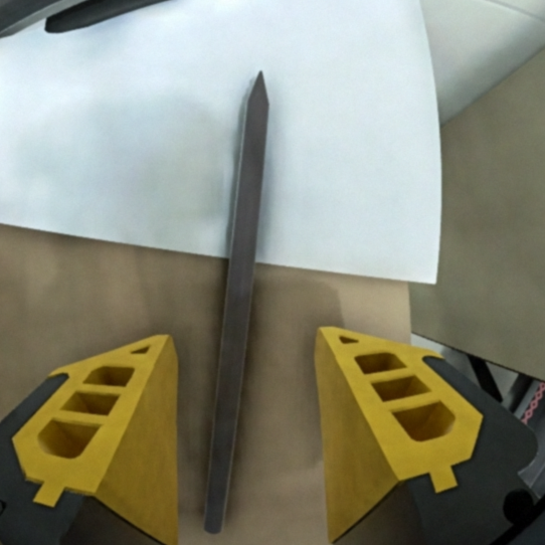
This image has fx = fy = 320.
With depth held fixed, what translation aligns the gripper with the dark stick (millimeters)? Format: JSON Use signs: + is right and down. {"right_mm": -3, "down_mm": -3}
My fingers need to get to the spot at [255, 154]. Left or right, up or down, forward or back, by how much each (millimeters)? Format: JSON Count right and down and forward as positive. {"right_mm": 4, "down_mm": -47, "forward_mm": 35}
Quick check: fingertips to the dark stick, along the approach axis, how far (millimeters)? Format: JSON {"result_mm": 7}
